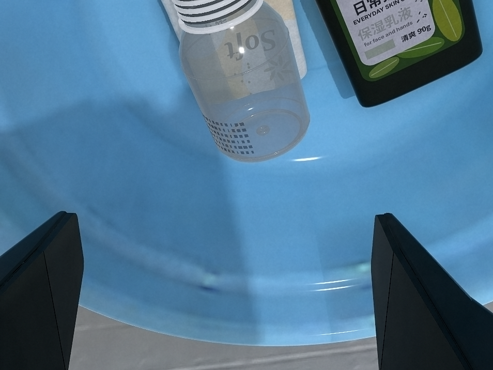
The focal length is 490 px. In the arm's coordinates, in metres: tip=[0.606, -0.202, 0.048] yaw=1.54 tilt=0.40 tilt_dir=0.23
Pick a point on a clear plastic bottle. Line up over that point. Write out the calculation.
Clear plastic bottle: pixel (233, 63)
Going straight down, the gripper lands at: (210, 27)
Gap right in the picture ≈ 0.007 m
Gap up in the picture ≈ -0.012 m
Picture right, in the arm's axes = (cos(yaw), sin(yaw)) = (cos(1.54), sin(1.54)) = (0.031, 1.000)
Picture up, in the arm's axes = (-sin(yaw), cos(yaw)) = (-1.000, 0.031)
Move = gap right * picture right + gap up * picture up = 0.007 * (0.031, 1.000) + (-0.012) * (-1.000, 0.031) = (0.012, 0.007) m
New position = tip + move = (0.606, -0.202) + (0.012, 0.007) = (0.618, -0.195) m
Length of the move = sqrt(0.012^2 + 0.007^2) = 0.014 m
Lined up before the move (within 0.02 m)? 0.014 < 0.02, so yes
